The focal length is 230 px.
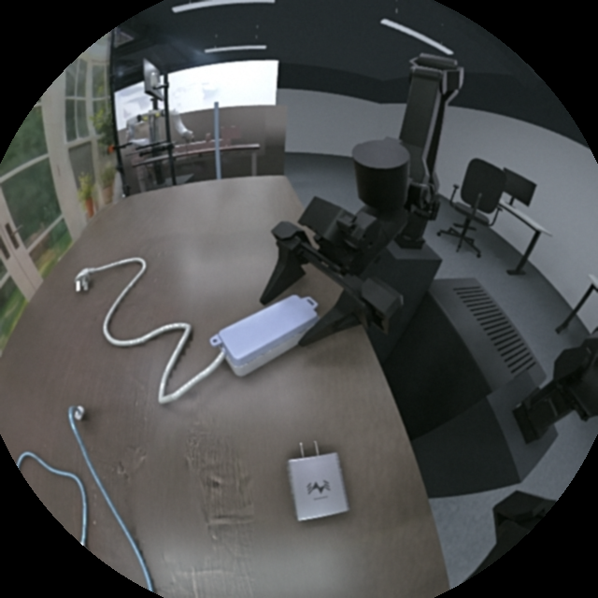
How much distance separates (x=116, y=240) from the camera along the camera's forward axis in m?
0.429

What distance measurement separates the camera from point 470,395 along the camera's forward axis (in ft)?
1.160

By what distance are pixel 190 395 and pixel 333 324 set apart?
166 millimetres

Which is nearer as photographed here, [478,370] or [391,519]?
[391,519]

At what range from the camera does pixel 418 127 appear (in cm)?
20.8

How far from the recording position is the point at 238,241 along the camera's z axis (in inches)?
16.68

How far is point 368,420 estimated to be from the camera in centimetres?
19.4

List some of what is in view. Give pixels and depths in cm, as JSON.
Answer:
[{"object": "power strip cord", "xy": [164, 380], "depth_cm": 20.2}, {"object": "silver charger adapter", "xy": [310, 493], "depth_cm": 12.4}]

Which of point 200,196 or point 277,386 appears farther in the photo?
point 200,196

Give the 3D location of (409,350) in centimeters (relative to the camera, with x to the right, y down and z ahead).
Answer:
(32.1, 15.0, 59.0)

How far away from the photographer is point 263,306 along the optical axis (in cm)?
30.0

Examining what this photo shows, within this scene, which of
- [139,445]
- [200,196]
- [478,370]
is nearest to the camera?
[139,445]

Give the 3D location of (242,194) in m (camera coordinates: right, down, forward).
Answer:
(-0.178, -0.328, 0.646)

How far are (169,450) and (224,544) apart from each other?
0.331 ft

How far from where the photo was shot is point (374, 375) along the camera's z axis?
23.3cm

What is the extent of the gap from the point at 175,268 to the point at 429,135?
1.466 feet

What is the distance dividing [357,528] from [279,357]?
7.71 inches

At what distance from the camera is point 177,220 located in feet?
1.632
